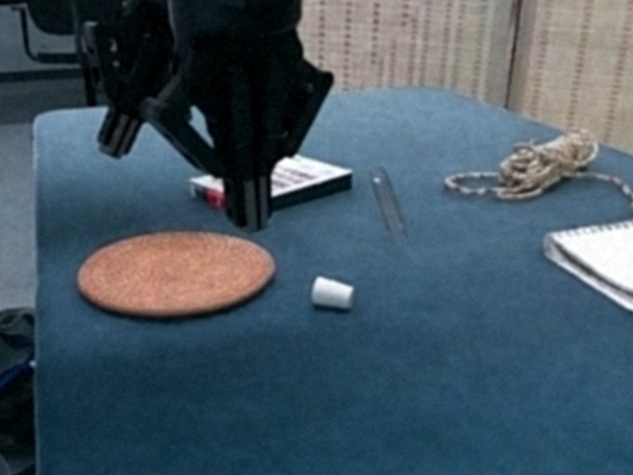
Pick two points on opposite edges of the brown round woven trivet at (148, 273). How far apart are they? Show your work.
True span ≈ 15.4 cm
Endpoints: (79, 273), (273, 273)
Apparent span = 273 − 79 = 194 px
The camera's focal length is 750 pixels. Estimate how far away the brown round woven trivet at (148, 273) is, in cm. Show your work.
Depth = focal length × true span / apparent span = 750 × 15.4 / 194 = 59.5 cm
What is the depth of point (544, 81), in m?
1.330
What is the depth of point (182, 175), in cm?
86.9
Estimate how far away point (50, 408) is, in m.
0.438
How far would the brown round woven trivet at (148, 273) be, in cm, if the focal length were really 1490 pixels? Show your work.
Depth = focal length × true span / apparent span = 1490 × 15.4 / 194 = 118.3 cm
